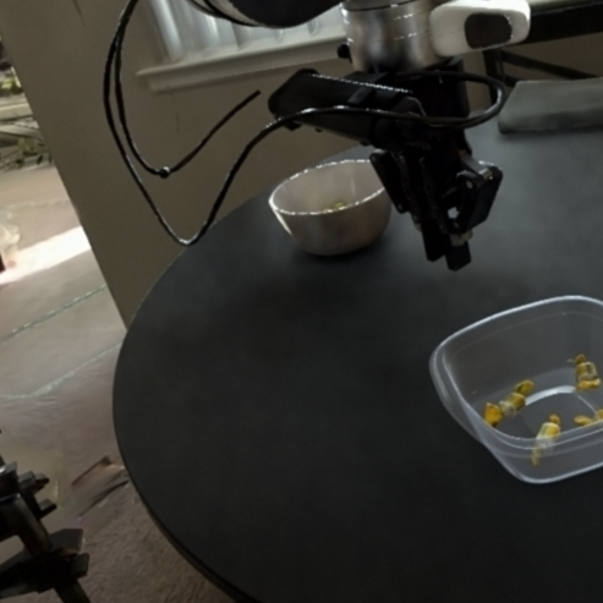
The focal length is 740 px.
Which object has the greater depth, the gray folded cloth at (547, 104) or the white bowl at (289, 202)?
The gray folded cloth
Find the difference in distance from the camera, pixel (393, 312) versus pixel (3, 593). Round it. Spell it out.
Five inches
Depth to the sweet at (506, 404), please. Round it. Spell it out.
Twenty-three inches
What depth does the camera see pixel (152, 558) at? Round it. Spell it out.
Sixty-three inches
Depth reading at pixel (396, 42)? Round it. Spell it out.
Twenty inches
Work out how far pixel (279, 336) is from the camera's viewpoint. Round it. Spell it out.
Thirty-one inches
Find the distance between pixel (517, 155) and the camera. Round it. Spell it out.
Forty-two inches
